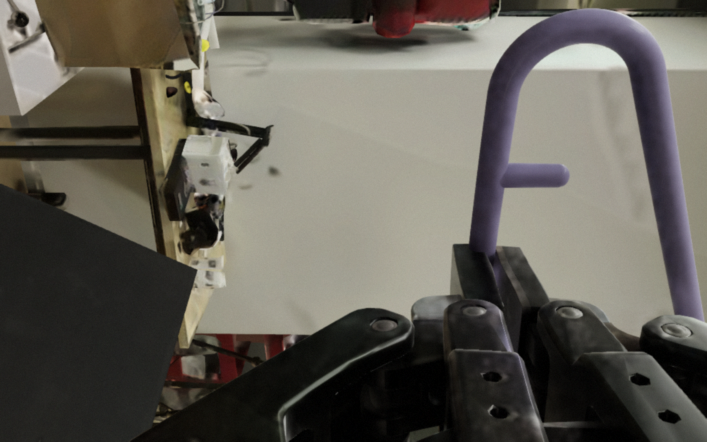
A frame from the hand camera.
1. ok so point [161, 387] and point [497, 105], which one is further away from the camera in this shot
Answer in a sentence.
Point [161, 387] is deeper.
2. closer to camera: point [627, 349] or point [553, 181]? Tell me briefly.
Point [627, 349].
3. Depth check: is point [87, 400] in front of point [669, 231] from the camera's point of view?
No
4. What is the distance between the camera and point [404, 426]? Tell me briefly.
13 centimeters.
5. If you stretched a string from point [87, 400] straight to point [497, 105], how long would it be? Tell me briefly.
roughly 77 centimeters
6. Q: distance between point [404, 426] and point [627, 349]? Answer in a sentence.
My estimate is 5 centimeters.
